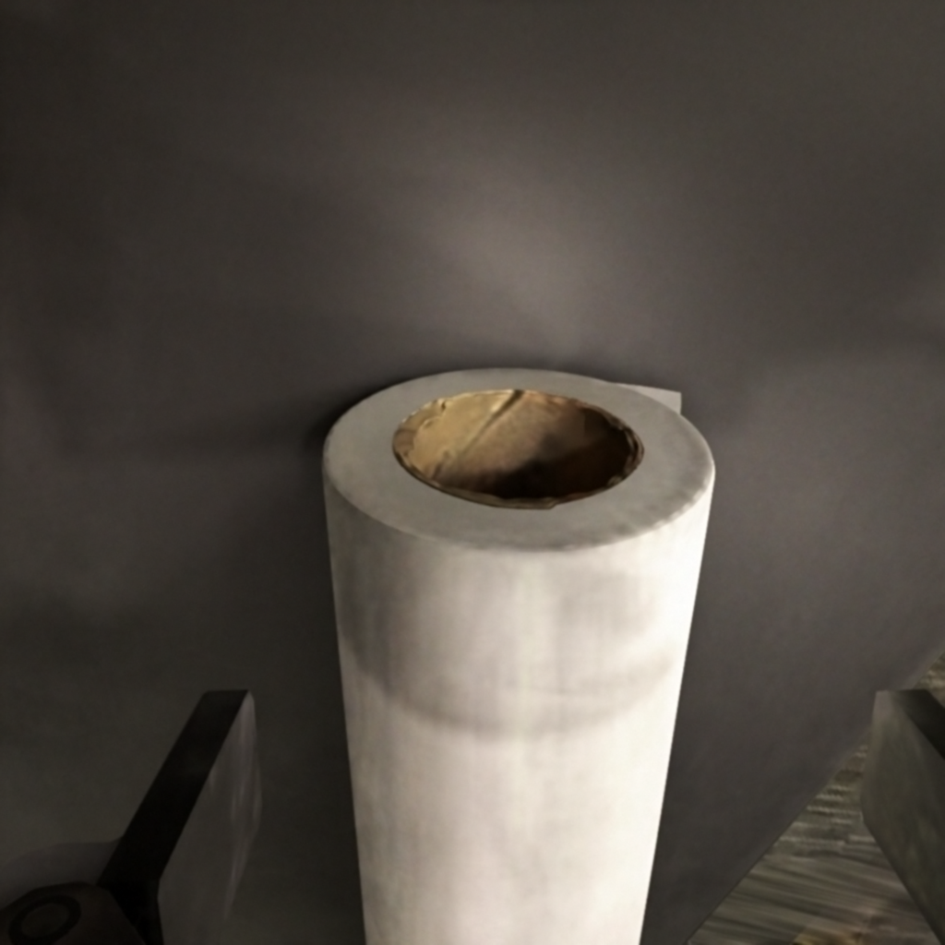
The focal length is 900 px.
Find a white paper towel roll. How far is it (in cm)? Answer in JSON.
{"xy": [463, 740], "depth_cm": 14.1}
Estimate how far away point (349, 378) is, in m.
0.18
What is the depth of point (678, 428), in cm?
15.5
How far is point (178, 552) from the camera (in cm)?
19.6
